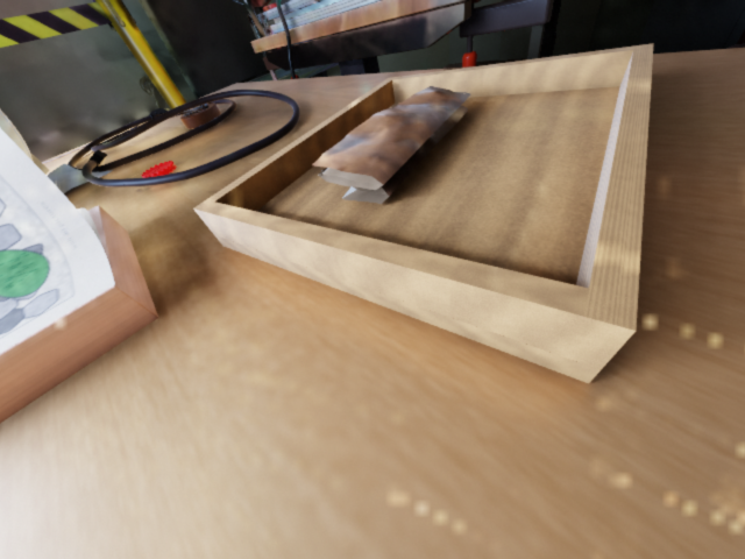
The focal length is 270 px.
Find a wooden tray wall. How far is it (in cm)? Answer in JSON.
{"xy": [547, 316], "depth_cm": 6.0}
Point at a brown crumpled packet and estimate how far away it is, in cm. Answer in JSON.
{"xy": [413, 134], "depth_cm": 13.8}
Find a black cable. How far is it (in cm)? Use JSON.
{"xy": [197, 171], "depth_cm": 24.3}
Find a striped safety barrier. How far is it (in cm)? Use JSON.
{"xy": [63, 23], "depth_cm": 76.7}
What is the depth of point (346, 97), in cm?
32.5
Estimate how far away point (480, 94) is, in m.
0.20
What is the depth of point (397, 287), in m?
0.09
